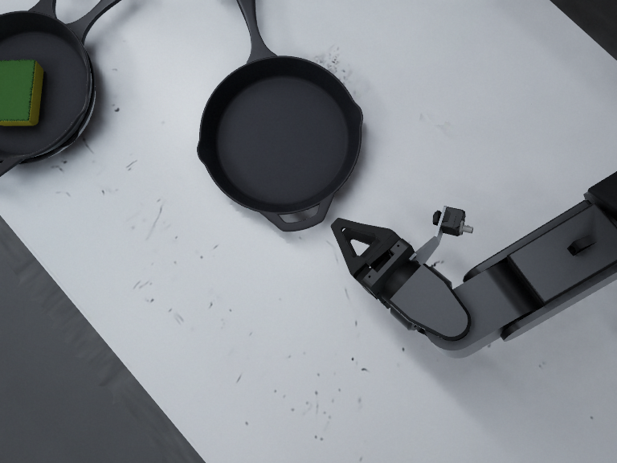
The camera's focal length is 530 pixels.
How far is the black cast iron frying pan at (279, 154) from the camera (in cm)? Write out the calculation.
True size ≈ 22.0 cm
Edges: (209, 97), (361, 143)
Apparent size = √((361 - 209)² + (143 - 97)²) = 159 px
Depth = focal length × true size / apparent size = 530 × 22.0 / 159 = 73.3 cm
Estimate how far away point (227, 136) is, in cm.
75.7
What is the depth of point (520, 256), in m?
0.539
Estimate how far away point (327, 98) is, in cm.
76.0
